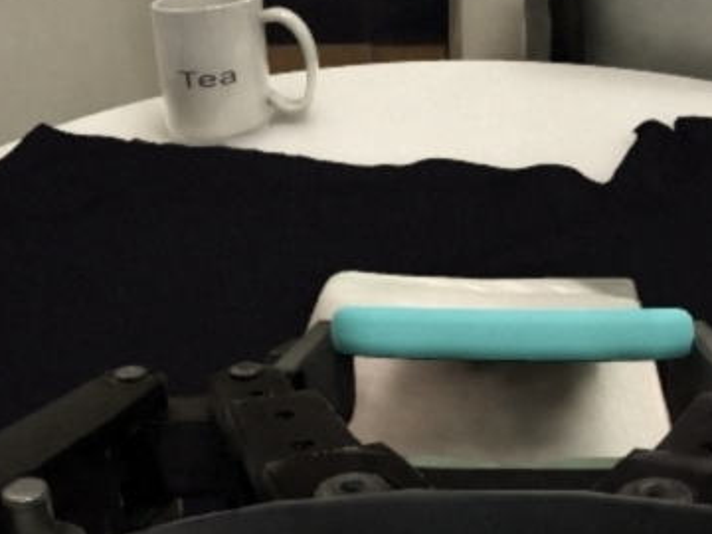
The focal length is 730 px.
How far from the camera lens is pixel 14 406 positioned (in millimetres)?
282

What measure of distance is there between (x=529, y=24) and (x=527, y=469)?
2.357 ft

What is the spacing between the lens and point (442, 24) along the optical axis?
126.7 cm

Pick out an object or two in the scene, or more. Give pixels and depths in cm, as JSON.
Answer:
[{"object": "white mug", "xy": [204, 86], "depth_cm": 48.7}, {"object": "light blue rounded slab", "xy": [606, 333], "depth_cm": 12.3}]

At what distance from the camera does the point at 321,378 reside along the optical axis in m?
0.133

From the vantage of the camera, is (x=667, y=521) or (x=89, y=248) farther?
(x=89, y=248)

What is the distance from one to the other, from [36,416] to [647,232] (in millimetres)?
328

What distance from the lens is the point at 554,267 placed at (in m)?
0.337

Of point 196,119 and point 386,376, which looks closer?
point 386,376

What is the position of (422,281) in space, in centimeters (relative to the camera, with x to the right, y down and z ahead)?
(2.7, 0.6, 29.4)

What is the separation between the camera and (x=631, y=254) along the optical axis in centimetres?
34.1

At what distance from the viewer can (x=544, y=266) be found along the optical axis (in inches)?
13.33

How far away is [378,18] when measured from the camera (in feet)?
4.198

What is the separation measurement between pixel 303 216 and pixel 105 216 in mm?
120

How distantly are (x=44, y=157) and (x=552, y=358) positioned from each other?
18.49 inches

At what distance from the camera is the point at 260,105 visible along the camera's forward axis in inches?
20.32

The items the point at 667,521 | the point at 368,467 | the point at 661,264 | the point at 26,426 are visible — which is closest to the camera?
the point at 667,521

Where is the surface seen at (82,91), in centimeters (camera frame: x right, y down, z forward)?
(-46.0, -26.9, 112.6)
